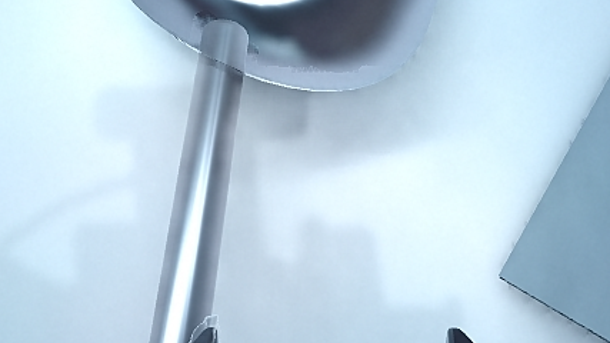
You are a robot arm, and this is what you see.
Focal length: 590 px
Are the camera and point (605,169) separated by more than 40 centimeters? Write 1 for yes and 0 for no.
0
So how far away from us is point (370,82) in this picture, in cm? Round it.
21
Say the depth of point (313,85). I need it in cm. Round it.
22
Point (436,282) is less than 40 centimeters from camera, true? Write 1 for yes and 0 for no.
1
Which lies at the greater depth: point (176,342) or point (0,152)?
point (0,152)
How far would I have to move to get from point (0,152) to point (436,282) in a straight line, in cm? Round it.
20
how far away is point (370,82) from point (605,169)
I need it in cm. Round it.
9
